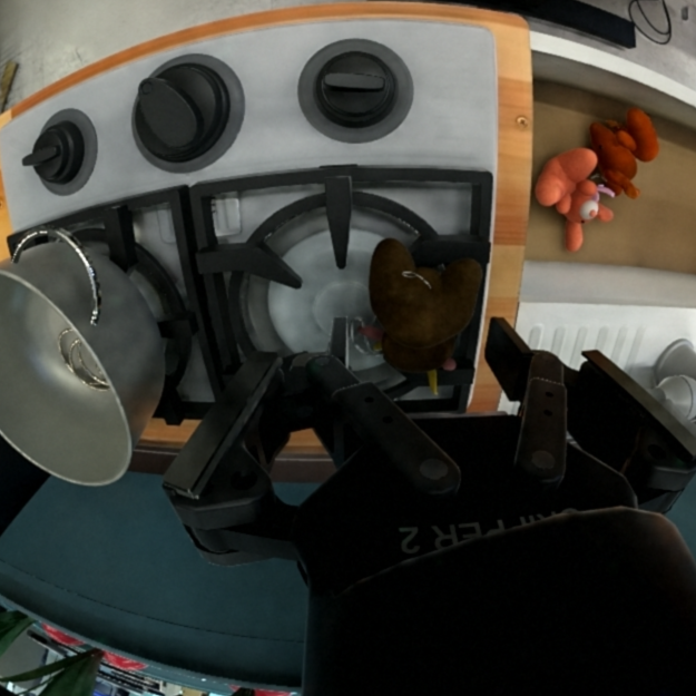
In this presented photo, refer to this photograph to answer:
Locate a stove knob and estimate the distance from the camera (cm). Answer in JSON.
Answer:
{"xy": [184, 104], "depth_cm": 11.7}

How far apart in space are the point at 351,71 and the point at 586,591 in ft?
0.53

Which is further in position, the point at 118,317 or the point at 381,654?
the point at 118,317

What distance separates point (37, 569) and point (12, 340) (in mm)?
130

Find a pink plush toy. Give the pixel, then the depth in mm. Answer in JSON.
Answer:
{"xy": [570, 182], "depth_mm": 218}

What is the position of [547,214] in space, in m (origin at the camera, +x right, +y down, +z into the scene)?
(0.162, -0.109, 0.255)

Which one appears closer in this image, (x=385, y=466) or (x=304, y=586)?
(x=385, y=466)

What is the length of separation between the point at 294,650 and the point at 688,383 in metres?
0.27

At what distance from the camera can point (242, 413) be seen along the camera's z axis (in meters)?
0.09

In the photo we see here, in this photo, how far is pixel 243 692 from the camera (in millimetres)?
104

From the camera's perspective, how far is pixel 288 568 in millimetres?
146

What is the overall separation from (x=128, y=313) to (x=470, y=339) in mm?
160

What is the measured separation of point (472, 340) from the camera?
0.592ft

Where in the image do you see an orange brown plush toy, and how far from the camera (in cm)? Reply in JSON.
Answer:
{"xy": [613, 153], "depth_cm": 19.5}

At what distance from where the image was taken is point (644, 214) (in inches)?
9.81

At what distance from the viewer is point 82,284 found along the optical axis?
11.3 centimetres

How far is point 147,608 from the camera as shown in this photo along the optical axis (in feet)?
0.39

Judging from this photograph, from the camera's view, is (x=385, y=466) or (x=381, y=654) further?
(x=385, y=466)

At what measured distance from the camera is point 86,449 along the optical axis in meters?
0.16

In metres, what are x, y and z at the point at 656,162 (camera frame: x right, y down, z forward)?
(0.280, -0.170, 0.219)

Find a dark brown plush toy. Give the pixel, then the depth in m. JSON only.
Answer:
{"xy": [434, 314], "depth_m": 0.132}
